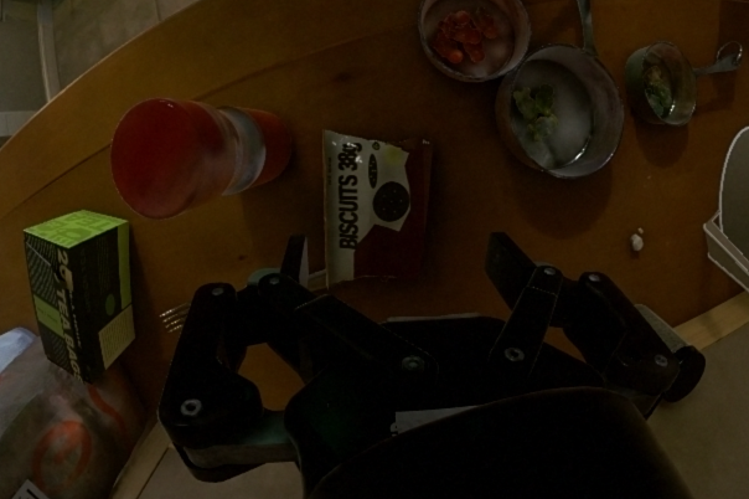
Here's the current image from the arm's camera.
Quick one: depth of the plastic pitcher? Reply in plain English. In this image, the depth of the plastic pitcher is roughly 17.5 centimetres.
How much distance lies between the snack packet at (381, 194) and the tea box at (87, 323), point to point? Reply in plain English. The actual distance between the snack packet at (381, 194) and the tea box at (87, 323) is close to 24.0 centimetres.
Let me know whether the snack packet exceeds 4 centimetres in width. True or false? True.
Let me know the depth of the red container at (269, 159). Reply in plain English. The camera is separated from the red container at (269, 159) by 20.9 centimetres.
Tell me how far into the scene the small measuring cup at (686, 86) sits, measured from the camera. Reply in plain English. The small measuring cup at (686, 86) appears at a camera distance of 17.4 centimetres.
